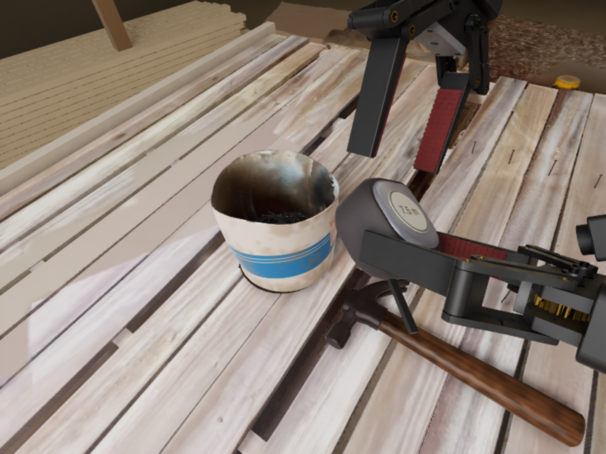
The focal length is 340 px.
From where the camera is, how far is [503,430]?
47.2 centimetres

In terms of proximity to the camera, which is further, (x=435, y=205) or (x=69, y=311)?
(x=435, y=205)

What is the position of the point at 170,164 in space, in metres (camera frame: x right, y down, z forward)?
(-0.293, -0.139, 0.755)

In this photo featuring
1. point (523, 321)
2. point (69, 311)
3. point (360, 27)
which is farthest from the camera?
point (69, 311)

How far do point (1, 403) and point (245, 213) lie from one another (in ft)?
1.335

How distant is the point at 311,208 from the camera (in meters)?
0.576

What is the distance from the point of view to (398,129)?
0.770 meters

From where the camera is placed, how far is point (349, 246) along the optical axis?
26.2 cm

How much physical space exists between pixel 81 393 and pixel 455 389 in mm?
471

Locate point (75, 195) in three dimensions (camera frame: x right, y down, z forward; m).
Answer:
(-0.464, -0.064, 0.695)

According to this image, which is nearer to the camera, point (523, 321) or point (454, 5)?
point (523, 321)

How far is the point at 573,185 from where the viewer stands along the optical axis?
62.0cm

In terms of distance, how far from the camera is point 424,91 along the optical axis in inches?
34.24

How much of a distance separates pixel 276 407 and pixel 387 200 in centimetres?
40.4

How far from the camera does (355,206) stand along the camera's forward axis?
10.13 inches

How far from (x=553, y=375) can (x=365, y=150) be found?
1.293 ft

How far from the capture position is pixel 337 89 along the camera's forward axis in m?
0.911

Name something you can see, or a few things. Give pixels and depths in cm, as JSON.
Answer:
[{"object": "wooden plank", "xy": [15, 415], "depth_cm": 43.0}]
